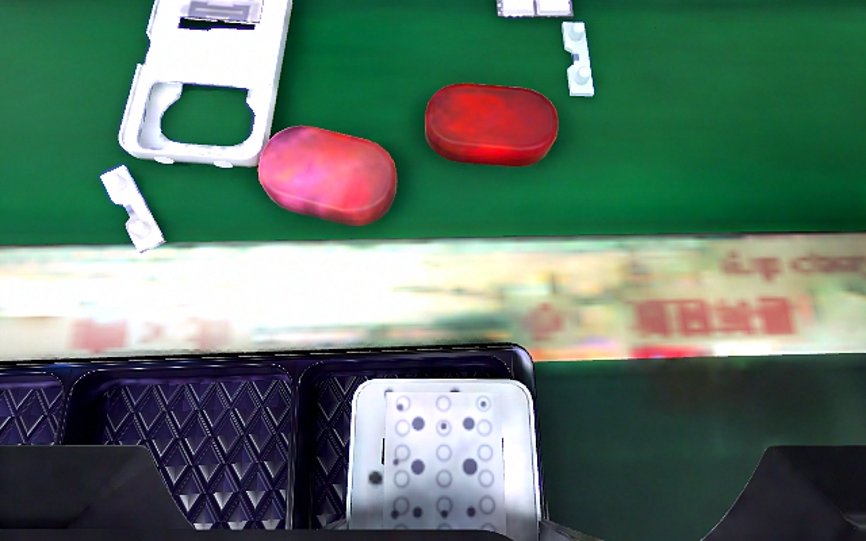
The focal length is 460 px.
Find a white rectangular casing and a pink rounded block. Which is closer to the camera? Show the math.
White rectangular casing: pixel (370, 505), depth ≈ 14.4 cm
Pink rounded block: pixel (353, 172), depth ≈ 19.3 cm
Compare the depths: 14.4 < 19.3
Closer to the camera: white rectangular casing
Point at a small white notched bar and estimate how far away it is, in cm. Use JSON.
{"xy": [142, 221], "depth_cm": 19.5}
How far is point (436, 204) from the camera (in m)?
0.205
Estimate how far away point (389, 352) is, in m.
0.170
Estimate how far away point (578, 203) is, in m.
0.208
